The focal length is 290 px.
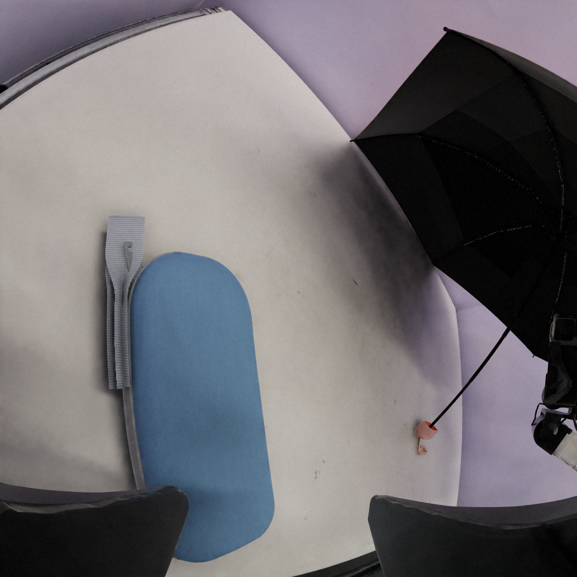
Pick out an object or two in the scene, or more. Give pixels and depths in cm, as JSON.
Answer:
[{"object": "umbrella", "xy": [511, 241], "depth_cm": 57.9}]

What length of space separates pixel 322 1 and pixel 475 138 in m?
0.364

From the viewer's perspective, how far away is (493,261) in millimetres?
663

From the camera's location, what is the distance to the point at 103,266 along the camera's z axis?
0.150 meters

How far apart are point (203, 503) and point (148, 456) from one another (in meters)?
0.037

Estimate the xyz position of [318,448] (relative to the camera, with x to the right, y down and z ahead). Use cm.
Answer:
(2.8, 14.9, 24.4)

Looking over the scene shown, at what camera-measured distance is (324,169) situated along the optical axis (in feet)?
1.330

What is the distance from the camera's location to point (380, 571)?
0.843 feet

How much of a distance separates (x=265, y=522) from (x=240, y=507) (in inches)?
0.97

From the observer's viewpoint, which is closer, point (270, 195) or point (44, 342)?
point (44, 342)

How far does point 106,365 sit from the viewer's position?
13.7 cm

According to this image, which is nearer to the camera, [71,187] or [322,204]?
[71,187]

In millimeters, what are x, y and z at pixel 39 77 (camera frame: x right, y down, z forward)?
(-199, -168, 128)

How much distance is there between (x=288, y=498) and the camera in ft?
0.660

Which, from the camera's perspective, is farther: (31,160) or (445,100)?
(445,100)

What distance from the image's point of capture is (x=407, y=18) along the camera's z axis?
1.056 ft

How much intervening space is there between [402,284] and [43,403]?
0.544 meters

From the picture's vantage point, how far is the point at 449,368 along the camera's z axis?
69.2 cm
